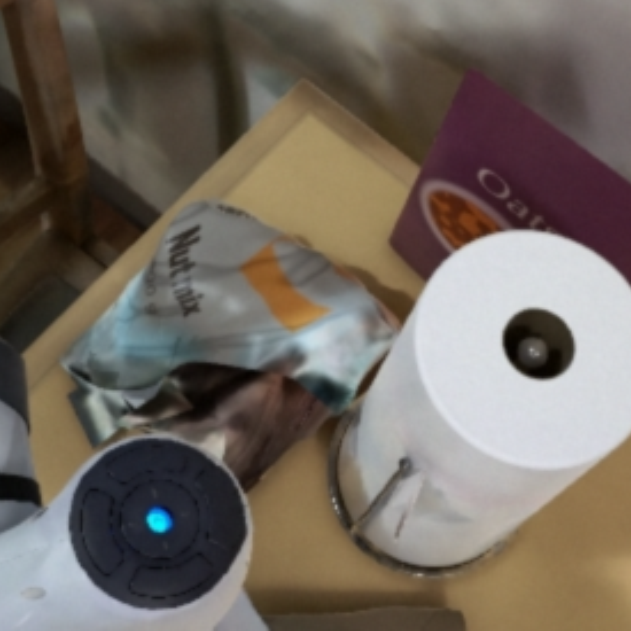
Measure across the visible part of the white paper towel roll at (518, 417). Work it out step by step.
Actual size ≈ 13.7 cm
Opposite edges: (392, 348), (598, 462)
Size in the image = √((598 − 392)² + (462 − 348)²) = 235 px
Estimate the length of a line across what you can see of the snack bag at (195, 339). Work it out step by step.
Actual size ≈ 16.6 cm
Opposite edges: (128, 284), (313, 435)
Size in the image = √((313 − 128)² + (435 − 284)²) = 239 px
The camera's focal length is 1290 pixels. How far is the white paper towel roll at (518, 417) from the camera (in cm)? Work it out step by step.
Depth = focal length × actual size ÷ size in the image = 1290 × 13.7 ÷ 235 = 75.2 cm
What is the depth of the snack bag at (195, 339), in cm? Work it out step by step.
Depth = focal length × actual size ÷ size in the image = 1290 × 16.6 ÷ 239 = 89.6 cm
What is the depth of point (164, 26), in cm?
134.3
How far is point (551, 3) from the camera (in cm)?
95.2
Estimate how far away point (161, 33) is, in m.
1.357
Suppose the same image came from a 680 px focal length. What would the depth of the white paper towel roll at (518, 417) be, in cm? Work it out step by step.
Depth = focal length × actual size ÷ size in the image = 680 × 13.7 ÷ 235 = 39.6 cm
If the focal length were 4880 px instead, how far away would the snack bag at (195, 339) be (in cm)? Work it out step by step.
Depth = focal length × actual size ÷ size in the image = 4880 × 16.6 ÷ 239 = 338.9 cm
